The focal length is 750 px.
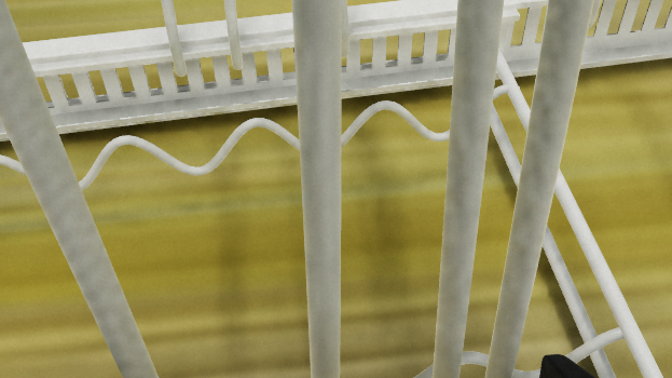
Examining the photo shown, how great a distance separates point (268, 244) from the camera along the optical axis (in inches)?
9.65

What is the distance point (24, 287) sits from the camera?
23.5 centimetres

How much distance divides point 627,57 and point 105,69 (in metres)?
0.201

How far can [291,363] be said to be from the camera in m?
0.216

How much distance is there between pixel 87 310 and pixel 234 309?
1.75 inches

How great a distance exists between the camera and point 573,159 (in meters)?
0.270

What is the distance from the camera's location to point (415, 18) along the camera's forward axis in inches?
10.45

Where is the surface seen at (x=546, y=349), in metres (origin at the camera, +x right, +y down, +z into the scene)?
(0.061, 0.047, 0.218)

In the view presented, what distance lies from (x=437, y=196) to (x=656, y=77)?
0.113 m

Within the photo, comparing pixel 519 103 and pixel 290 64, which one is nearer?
pixel 519 103

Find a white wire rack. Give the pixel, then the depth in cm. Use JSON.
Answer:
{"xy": [321, 25], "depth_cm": 5.4}

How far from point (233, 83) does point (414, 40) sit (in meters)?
0.083

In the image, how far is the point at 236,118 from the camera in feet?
0.939

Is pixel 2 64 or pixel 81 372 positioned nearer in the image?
pixel 2 64

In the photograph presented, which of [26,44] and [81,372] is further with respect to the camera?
[26,44]

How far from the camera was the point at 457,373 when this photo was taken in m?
0.099

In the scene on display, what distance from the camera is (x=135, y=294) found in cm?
23.3

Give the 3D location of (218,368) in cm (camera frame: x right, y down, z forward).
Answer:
(-3.4, 5.1, 21.5)
